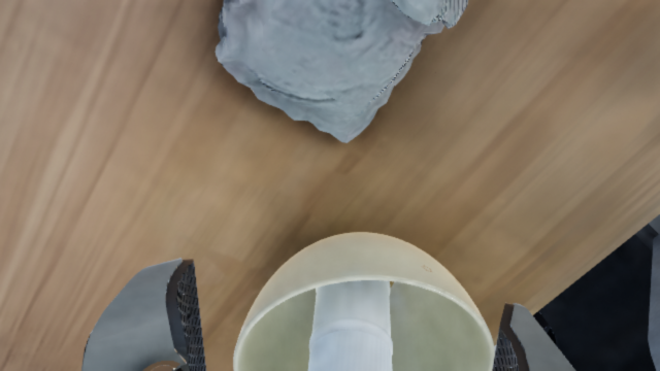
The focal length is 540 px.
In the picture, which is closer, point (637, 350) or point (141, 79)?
point (141, 79)

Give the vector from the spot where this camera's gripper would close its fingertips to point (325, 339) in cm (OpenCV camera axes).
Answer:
(-0.7, 2.9, 7.0)

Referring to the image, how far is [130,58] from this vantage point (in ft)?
0.737

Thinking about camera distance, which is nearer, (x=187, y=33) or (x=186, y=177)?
(x=187, y=33)

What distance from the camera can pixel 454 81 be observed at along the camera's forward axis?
0.232 metres

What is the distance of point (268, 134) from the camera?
9.66 inches

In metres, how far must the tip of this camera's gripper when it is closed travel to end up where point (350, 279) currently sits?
0.043

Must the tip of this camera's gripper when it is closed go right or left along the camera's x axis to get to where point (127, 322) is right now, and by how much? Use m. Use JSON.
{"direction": "left", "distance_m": 0.046}

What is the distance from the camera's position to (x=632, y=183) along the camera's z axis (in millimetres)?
262

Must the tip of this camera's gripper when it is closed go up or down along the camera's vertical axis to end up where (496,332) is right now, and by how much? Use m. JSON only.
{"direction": "down", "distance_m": 0.051}

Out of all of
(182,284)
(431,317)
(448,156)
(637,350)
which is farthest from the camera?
(637,350)

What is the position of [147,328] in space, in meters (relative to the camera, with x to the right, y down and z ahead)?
(-0.037, 0.029, 0.109)

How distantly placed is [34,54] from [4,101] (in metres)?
0.029

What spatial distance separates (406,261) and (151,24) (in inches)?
5.53

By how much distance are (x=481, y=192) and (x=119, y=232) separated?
0.603ft

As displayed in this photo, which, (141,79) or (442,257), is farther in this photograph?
(442,257)

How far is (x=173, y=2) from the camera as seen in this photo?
212mm

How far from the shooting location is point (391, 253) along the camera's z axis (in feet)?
0.725

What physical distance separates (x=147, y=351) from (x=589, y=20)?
0.205 metres

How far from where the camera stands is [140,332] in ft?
0.355

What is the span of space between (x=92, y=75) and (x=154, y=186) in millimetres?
59

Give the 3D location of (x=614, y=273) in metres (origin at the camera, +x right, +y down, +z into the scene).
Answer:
(0.359, 0.112, 0.682)

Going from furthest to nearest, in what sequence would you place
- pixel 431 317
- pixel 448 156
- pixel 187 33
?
pixel 431 317, pixel 448 156, pixel 187 33

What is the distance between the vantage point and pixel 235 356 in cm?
22.9

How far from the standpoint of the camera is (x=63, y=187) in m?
0.260

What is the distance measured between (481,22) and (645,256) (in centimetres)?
55.4

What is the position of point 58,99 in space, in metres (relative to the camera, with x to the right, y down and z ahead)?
(-0.118, -0.038, 0.235)
